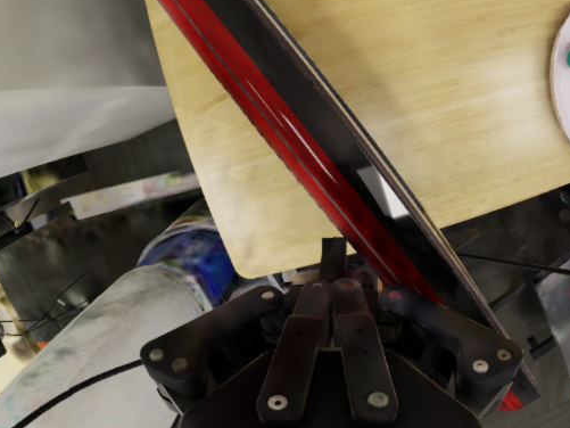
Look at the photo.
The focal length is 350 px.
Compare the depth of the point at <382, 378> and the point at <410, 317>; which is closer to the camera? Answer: The point at <382, 378>
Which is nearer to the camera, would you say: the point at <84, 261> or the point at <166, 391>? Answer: The point at <166, 391>
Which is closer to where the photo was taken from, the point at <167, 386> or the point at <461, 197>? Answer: The point at <167, 386>
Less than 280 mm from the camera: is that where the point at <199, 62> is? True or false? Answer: False
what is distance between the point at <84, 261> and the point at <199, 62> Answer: Roughly 1564 mm
